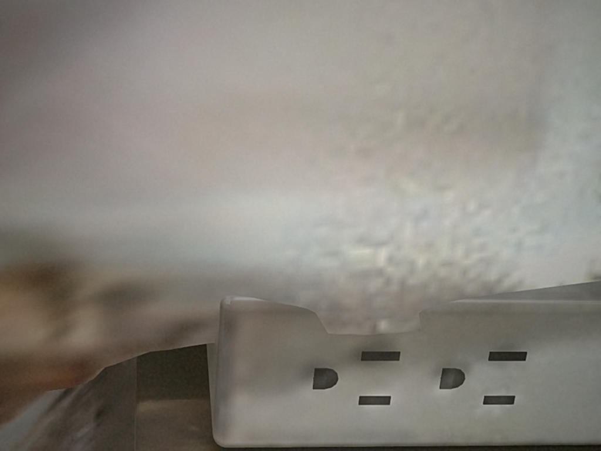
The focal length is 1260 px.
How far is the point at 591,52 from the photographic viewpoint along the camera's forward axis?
27.4 centimetres

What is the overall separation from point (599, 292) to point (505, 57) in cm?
6.0

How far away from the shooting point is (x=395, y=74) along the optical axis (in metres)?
0.262

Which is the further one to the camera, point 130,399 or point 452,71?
point 130,399

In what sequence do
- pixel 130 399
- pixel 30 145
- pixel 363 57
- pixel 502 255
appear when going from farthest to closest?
pixel 130 399 > pixel 502 255 > pixel 363 57 > pixel 30 145

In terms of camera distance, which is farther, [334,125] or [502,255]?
[502,255]

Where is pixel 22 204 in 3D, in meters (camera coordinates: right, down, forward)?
(-0.053, -0.004, 0.241)

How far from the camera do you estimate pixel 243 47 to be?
24.2 cm

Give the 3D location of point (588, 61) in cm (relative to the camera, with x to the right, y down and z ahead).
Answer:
(6.3, -3.6, 27.4)

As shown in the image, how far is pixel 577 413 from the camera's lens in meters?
0.301

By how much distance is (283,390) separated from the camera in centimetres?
28.8

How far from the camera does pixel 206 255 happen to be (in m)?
0.266

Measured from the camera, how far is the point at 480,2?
264mm

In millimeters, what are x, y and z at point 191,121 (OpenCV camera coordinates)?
(-21, -20, 242)

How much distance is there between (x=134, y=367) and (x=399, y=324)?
11.5 centimetres

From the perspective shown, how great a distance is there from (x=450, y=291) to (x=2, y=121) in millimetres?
108

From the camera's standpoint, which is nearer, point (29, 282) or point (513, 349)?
point (29, 282)

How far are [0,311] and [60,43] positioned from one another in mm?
69

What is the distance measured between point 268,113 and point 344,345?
62mm

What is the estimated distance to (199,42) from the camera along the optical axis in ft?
0.774

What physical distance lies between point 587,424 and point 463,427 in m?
0.031

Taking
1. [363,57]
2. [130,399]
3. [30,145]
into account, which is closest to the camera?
[30,145]

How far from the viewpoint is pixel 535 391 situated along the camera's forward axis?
0.971 ft
